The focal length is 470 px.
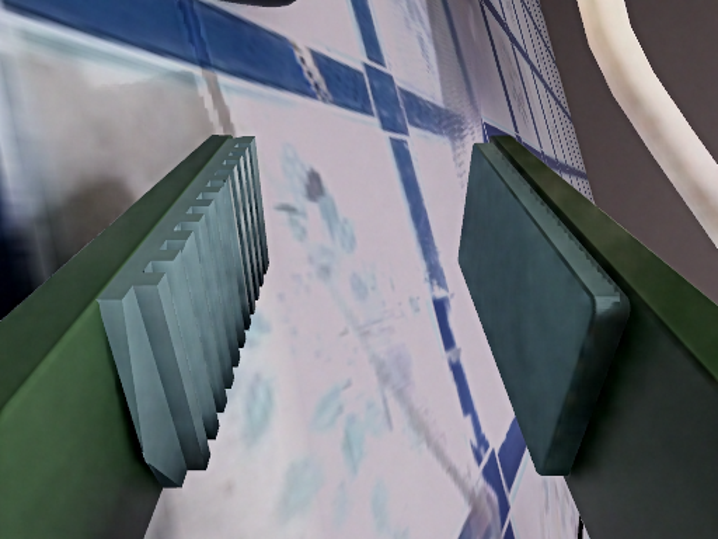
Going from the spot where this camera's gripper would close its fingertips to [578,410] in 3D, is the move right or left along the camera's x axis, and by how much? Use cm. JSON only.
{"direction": "right", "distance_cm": 2.0}

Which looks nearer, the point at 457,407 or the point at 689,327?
the point at 689,327

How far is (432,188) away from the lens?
0.948 feet

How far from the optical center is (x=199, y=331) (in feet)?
0.164

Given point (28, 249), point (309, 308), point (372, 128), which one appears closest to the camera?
point (28, 249)

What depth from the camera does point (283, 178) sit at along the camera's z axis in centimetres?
16.3

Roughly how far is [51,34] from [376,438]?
6.05 inches

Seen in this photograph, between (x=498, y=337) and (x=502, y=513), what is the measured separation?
0.244m

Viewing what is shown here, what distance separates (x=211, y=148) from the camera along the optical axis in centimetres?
7.0

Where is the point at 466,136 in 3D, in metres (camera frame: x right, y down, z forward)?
(0.089, -0.110, 0.388)

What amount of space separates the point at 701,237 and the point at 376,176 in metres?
1.867

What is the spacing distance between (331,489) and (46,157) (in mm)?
118

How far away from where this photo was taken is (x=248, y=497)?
0.119 metres

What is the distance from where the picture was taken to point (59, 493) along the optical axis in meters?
0.032

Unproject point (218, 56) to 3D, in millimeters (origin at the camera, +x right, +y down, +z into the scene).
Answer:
(-45, -68, 148)

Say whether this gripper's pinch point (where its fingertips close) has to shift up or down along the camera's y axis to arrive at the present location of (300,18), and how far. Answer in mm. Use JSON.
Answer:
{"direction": "up", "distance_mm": 96}

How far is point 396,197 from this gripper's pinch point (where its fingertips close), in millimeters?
161

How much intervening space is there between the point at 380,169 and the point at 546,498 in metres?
0.272

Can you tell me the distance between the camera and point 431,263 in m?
0.259

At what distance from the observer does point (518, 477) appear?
11.72 inches

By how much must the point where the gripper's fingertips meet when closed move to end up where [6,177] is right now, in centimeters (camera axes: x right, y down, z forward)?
(-6.7, -0.6, 0.7)

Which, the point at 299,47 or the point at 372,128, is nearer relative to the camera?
the point at 299,47

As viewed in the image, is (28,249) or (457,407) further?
(457,407)

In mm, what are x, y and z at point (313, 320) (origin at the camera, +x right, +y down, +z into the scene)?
(-15, 17, 158)

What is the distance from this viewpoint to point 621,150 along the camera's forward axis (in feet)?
5.756

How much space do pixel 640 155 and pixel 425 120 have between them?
1763mm

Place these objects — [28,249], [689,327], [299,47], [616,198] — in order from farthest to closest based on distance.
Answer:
1. [616,198]
2. [299,47]
3. [28,249]
4. [689,327]
